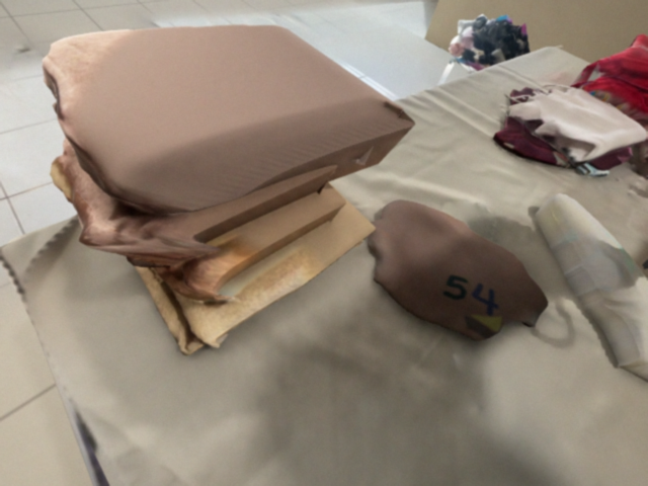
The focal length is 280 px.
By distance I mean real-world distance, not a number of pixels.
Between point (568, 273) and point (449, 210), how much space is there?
0.188 meters

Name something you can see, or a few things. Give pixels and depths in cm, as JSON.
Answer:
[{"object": "mauve-brown folded cloth", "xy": [215, 98], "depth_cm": 18.9}, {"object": "tan-brown folded cloth", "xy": [238, 249], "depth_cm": 24.0}, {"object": "brown folded cloth", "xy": [189, 230], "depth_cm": 20.1}, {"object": "white rolled garment", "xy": [570, 230], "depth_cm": 41.0}]

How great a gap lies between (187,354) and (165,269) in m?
0.091

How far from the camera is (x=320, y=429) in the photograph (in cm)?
26.5

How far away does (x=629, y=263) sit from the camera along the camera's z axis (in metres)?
0.365

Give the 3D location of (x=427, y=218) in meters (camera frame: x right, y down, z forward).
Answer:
(0.148, -0.035, 0.395)

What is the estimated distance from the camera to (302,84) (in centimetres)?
21.4

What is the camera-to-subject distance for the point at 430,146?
1.792 ft

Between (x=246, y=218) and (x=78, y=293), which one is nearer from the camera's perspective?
(x=246, y=218)

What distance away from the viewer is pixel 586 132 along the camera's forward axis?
534mm

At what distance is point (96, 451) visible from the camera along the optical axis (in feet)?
0.770

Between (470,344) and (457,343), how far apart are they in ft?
0.055

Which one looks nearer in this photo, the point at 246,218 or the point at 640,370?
the point at 246,218

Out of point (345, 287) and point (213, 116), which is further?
point (345, 287)

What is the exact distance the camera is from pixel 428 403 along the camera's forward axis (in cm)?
29.1

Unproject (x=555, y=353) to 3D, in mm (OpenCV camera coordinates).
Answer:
(285, 137, 342)

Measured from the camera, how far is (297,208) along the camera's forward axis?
27.9cm

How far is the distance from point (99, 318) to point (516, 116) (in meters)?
0.814
